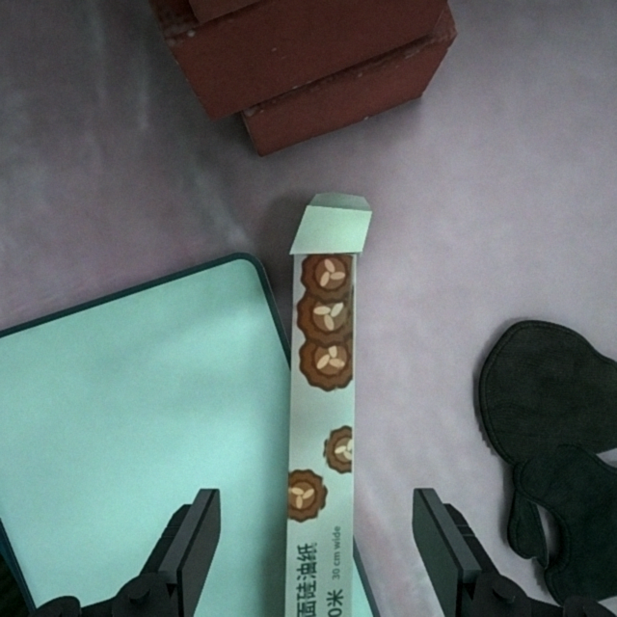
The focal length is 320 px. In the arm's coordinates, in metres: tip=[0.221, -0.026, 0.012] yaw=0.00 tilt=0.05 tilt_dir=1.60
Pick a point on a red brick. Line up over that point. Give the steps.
Red brick: pixel (371, 93)
Going straight down, the gripper lands at: (314, 443)
Error right in the image ~ 0.031 m
Error up in the image ~ 0.197 m
Image right, in the arm's axes = (cos(yaw), sin(yaw)) = (cos(0.00), sin(0.00)) = (1.000, 0.000)
Image up, in the arm's axes = (-sin(yaw), cos(yaw)) = (0.000, 1.000)
Move = error right * image right + error up * image up = 0.031 * (1.000, 0.000) + 0.197 * (0.000, 1.000) = (0.031, 0.197) m
Goal = tip + move = (0.221, -0.026) + (0.031, 0.197) = (0.252, 0.171) m
Distance to move = sqrt(0.031**2 + 0.197**2) = 0.199 m
Lined up before the move (within 0.02 m)? 0.199 >= 0.02, so no
